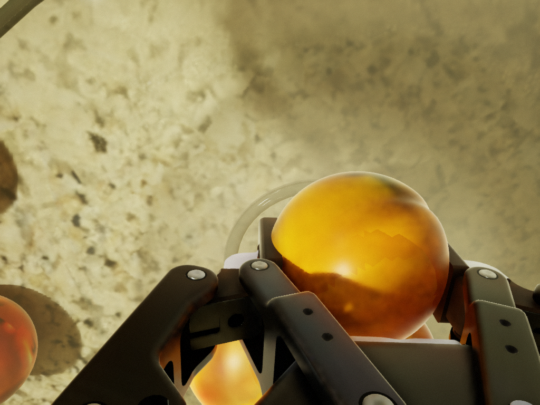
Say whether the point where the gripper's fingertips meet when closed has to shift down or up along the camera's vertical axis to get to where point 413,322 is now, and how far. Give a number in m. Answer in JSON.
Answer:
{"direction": "down", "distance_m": 0.021}

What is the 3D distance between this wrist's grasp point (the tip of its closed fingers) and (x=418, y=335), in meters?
0.058

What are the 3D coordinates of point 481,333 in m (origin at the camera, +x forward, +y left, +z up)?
(0.089, -0.047, -0.029)

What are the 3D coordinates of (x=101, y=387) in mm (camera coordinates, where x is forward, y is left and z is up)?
(73, 31, -34)

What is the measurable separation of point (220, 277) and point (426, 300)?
62 millimetres

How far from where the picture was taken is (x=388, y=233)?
0.115 metres

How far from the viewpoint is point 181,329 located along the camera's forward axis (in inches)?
3.77

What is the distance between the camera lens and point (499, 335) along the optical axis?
88 millimetres

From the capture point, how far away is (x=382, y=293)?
11.3 cm

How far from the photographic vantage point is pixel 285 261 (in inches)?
4.99

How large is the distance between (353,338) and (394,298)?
26 millimetres

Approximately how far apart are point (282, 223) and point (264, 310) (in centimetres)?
4.1

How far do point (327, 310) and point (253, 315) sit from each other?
0.031 m

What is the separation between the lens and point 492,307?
97mm

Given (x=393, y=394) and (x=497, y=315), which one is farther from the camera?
(x=497, y=315)

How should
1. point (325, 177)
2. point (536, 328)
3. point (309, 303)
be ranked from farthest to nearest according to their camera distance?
1. point (325, 177)
2. point (536, 328)
3. point (309, 303)

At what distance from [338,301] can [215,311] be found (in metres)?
0.035

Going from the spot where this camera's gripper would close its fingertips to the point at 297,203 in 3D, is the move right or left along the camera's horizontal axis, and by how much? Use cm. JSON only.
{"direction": "left", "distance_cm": 2.1}

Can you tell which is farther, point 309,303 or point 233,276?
point 233,276

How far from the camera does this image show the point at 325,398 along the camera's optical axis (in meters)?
0.072

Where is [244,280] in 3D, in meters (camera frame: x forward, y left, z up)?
(0.112, 0.007, -0.022)

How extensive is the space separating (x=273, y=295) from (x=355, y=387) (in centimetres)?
3.7

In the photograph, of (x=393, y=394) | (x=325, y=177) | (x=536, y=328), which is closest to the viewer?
(x=393, y=394)

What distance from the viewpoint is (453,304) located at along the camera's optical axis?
128mm

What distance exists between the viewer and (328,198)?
126mm

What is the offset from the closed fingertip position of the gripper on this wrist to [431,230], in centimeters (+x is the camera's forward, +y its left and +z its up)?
(-4.6, -1.9, 0.7)

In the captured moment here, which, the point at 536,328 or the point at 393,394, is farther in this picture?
the point at 536,328
